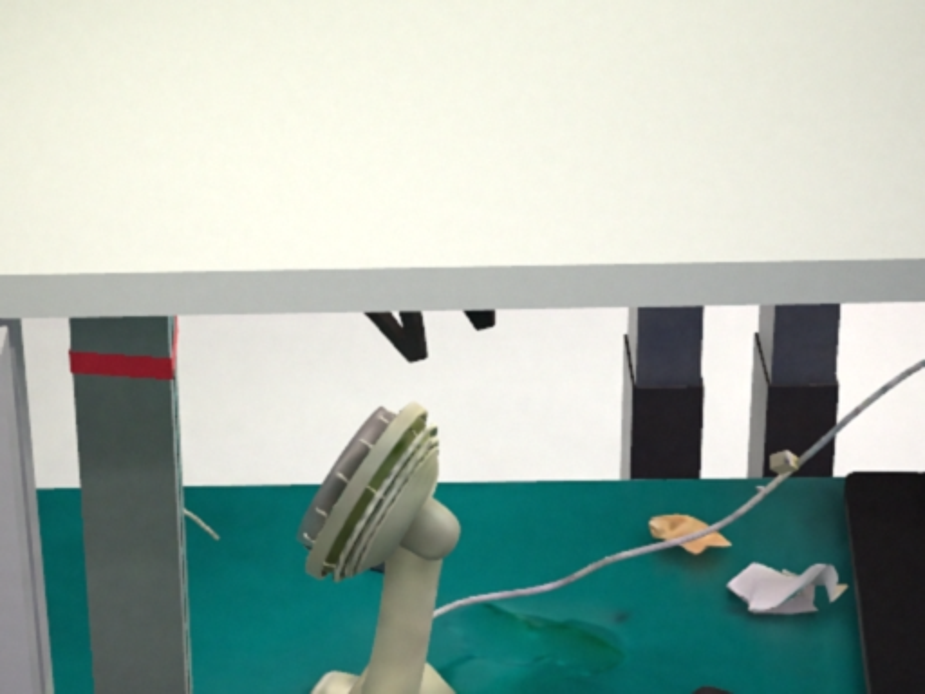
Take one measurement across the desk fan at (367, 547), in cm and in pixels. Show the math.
Real size: about 7.3 cm
Endpoints: (303, 547), (454, 547)
Size in pixels = 454 - 303 = 151 px
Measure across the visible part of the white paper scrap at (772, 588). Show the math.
Real size: about 6.3 cm
Endpoints: (726, 587), (843, 590)
Size in pixels = sqrt((843 - 726)^2 + (590 - 587)^2) = 117 px
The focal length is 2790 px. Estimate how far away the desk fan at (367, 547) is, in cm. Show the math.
Distance = focal length * real size / size in pixels = 2790 * 7.3 / 151 = 134.9 cm
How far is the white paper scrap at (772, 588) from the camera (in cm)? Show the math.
Distance = focal length * real size / size in pixels = 2790 * 6.3 / 117 = 150.2 cm
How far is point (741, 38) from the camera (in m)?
0.812
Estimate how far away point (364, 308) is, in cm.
68.7
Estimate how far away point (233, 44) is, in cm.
81.0
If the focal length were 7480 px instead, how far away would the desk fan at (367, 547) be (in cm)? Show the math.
Distance = focal length * real size / size in pixels = 7480 * 7.3 / 151 = 361.6 cm
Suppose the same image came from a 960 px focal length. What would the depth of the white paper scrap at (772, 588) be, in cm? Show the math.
Distance = focal length * real size / size in pixels = 960 * 6.3 / 117 = 51.7 cm
